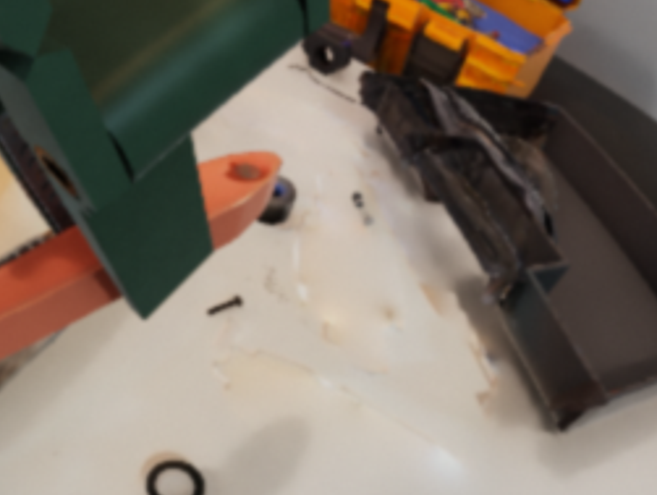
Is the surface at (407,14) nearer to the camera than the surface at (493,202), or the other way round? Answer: The surface at (493,202) is in front.
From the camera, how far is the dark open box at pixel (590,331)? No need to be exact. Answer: It's about 34 centimeters away.
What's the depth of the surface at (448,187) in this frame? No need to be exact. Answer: Roughly 32 centimeters from the viewpoint.
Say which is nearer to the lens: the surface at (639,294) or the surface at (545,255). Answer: The surface at (545,255), it seems.
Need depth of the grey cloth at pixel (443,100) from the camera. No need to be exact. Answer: That's 38 centimeters.
